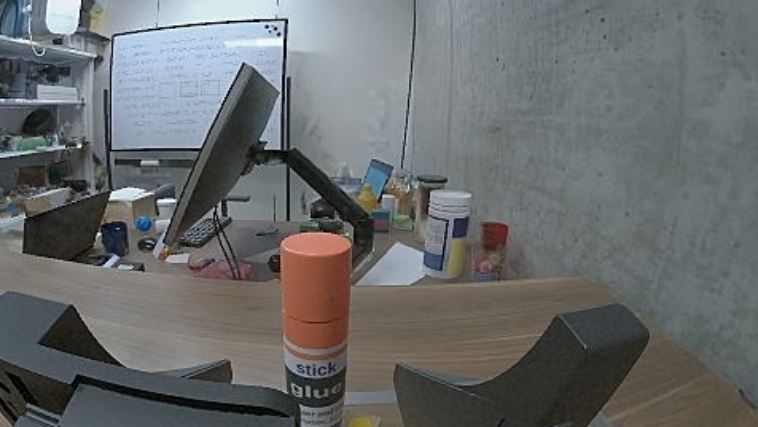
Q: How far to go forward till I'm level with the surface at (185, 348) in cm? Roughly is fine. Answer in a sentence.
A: The approach depth from the fingertips to the surface at (185, 348) is about 17cm.
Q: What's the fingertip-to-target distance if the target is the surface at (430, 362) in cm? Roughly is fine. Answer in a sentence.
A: The surface at (430, 362) is located 27cm from the end effector's fingertips.
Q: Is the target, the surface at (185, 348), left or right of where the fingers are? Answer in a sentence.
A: Measured against the claw, the surface at (185, 348) lies left.
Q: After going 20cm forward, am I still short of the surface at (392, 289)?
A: yes
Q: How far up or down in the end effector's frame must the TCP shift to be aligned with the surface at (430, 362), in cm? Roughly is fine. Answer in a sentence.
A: The TCP, moving up or down in the gripper's own frame to center on the surface at (430, 362), needs to go 18cm down.
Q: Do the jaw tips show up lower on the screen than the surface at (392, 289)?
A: Yes.
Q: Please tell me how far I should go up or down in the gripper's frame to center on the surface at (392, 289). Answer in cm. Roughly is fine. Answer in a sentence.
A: The up/down move of the end effector in its own frame that lines it up with the surface at (392, 289) is 22cm down.
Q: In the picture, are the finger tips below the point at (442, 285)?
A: Yes.
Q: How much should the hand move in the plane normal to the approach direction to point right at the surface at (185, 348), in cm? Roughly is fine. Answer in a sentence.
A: To center the surface at (185, 348) on the tool axis, the gripper moves 16cm to the left and 18cm down.
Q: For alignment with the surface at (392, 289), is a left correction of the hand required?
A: no
